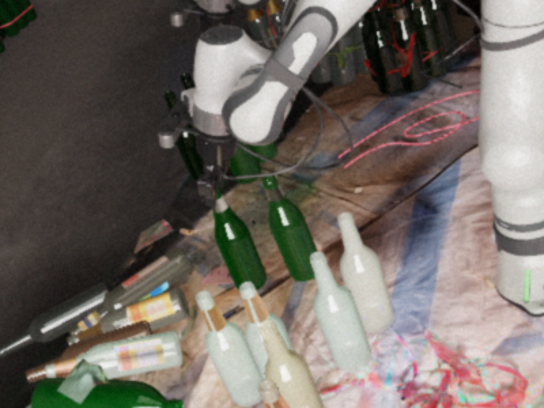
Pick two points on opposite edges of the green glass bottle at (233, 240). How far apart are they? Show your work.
Physical size ≈ 7.1 cm
Edges: (217, 247), (250, 234)
Apparent size = √((250 − 217)² + (247 − 234)²) = 35 px
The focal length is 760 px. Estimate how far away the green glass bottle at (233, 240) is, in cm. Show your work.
Depth = focal length × physical size / apparent size = 760 × 7.1 / 35 = 154.2 cm
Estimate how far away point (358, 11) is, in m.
1.090
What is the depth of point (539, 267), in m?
1.300
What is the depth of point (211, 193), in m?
1.404
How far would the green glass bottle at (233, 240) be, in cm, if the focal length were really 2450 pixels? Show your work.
Depth = focal length × physical size / apparent size = 2450 × 7.1 / 35 = 497.0 cm
